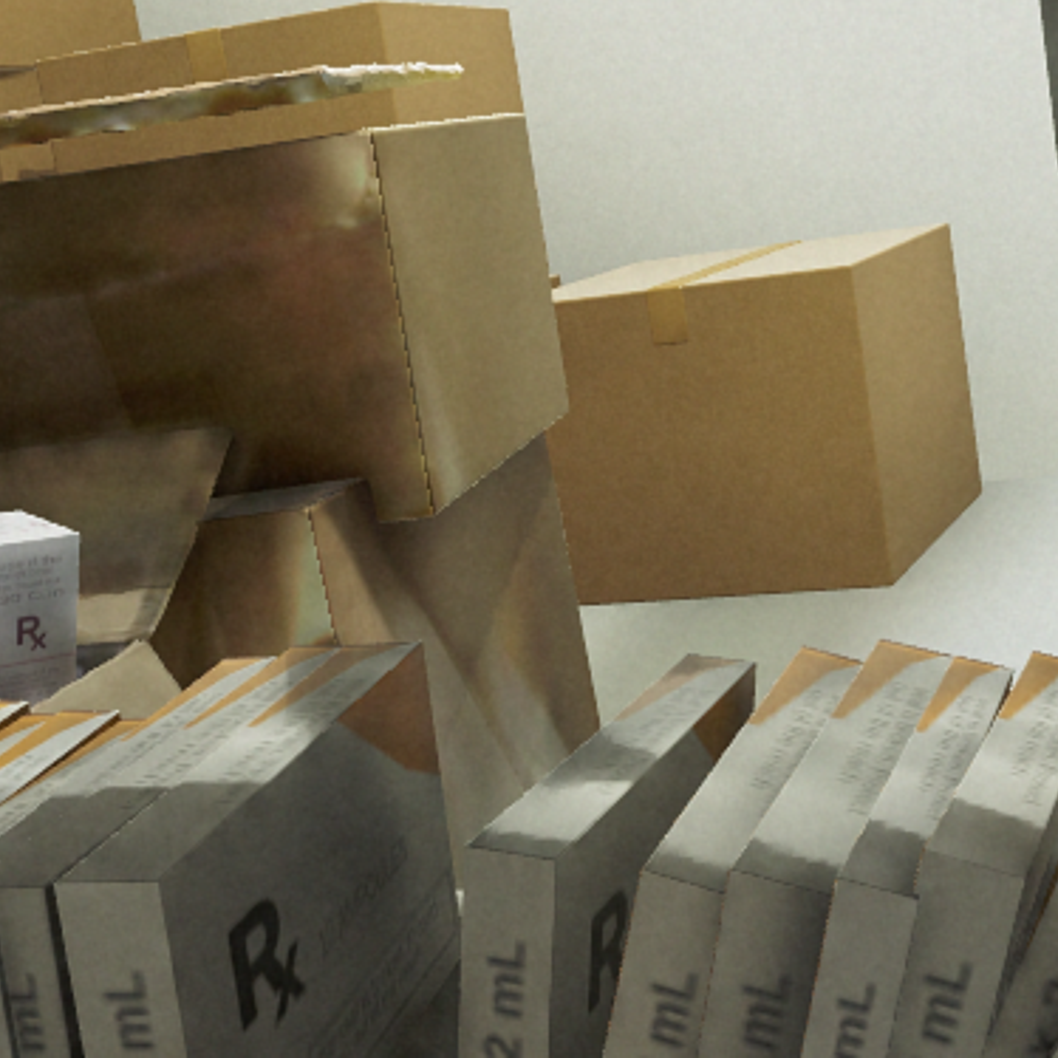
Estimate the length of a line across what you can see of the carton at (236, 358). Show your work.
Actual size ~ 22.3 cm
Endpoints: (207, 152), (255, 491)
Size in pixels = sqrt((255 - 207)**2 + (491 - 152)**2) = 342 px
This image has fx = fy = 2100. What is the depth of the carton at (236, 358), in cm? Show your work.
Depth = focal length * actual size / size in pixels = 2100 * 22.3 / 342 = 136.9 cm
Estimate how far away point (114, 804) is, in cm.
40.2
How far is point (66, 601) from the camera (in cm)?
117.6
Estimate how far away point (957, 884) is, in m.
0.34
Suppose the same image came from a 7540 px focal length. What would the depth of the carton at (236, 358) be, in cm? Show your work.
Depth = focal length * actual size / size in pixels = 7540 * 22.3 / 342 = 491.6 cm
